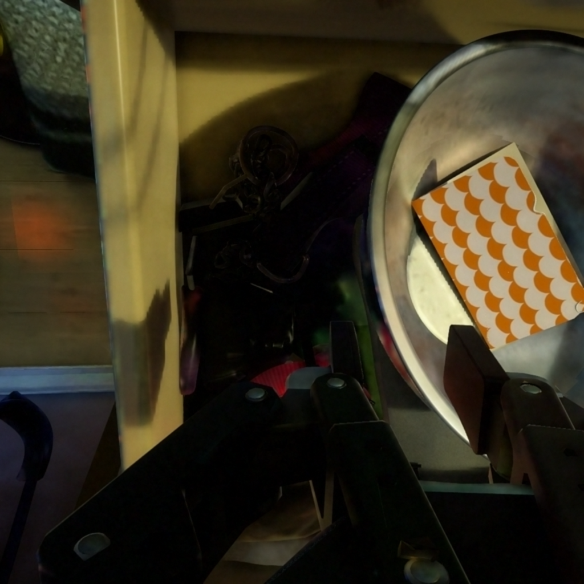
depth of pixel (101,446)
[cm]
around 31.3 cm
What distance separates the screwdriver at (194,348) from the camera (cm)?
around 31.7 cm
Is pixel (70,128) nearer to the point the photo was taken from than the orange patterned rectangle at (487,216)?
no
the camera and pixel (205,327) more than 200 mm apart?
yes
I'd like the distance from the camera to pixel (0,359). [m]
around 1.185 m
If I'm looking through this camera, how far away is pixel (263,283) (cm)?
around 35.8 cm
